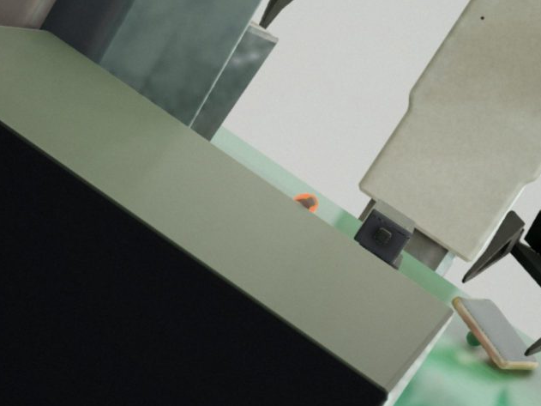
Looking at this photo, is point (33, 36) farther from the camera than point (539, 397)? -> no
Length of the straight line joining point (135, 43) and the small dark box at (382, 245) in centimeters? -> 84 cm
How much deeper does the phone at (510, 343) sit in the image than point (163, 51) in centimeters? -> 89 cm
